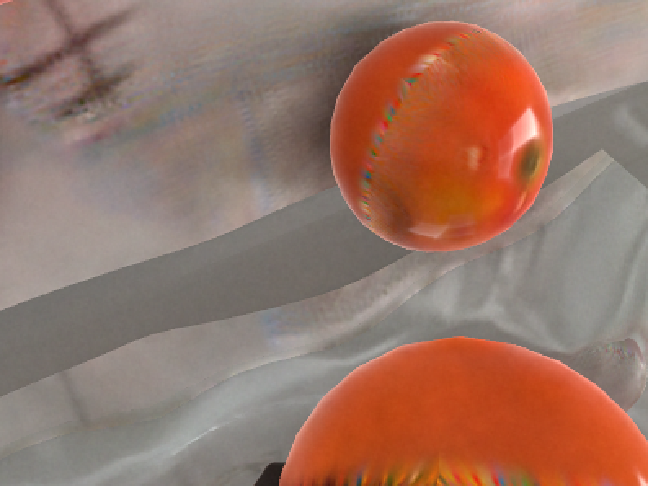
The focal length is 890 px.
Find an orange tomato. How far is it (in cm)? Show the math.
Location: (408, 149)
Endpoints: (441, 21), (441, 251)
Apparent span = 251 − 21 = 230 px
Real span ≈ 4.4 cm
Distance = focal length × real span / apparent span = 890 × 4.4 / 230 = 17.0 cm
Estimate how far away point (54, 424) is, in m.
0.181
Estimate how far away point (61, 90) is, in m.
0.163
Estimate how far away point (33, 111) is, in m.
0.161
